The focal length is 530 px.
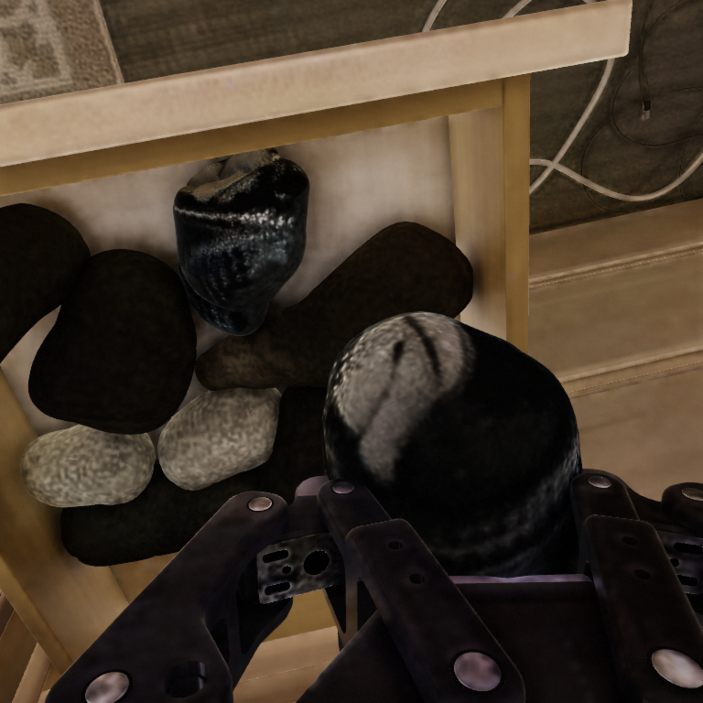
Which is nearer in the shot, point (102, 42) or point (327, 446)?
point (327, 446)

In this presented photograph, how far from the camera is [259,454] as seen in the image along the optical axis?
0.356 m

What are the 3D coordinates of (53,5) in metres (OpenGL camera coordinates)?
(-0.393, 0.456, -0.693)

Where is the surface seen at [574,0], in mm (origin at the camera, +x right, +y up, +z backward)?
(330, 519, -777)

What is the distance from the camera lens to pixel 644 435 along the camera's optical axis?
0.447m

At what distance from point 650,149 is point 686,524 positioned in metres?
0.975

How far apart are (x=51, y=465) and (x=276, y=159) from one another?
23.6 centimetres

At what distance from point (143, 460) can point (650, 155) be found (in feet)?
3.096

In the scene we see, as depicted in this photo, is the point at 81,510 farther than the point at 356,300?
Yes

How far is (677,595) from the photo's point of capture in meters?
0.079

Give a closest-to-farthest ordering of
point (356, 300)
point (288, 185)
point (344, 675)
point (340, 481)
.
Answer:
1. point (344, 675)
2. point (340, 481)
3. point (288, 185)
4. point (356, 300)

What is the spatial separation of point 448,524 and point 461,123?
242mm

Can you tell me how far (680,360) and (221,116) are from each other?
53.7 cm

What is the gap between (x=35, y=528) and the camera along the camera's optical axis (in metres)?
0.344

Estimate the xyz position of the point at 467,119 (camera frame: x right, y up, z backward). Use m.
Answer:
(0.062, 0.124, -0.281)

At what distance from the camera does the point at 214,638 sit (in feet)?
0.315

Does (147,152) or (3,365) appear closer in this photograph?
(147,152)

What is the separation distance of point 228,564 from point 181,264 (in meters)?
0.223

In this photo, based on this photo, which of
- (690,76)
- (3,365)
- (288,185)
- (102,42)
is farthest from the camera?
(690,76)

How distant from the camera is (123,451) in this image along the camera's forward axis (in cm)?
34.1

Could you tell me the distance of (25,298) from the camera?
0.250 m

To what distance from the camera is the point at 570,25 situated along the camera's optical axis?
19.5 cm

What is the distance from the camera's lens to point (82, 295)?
27.8 cm
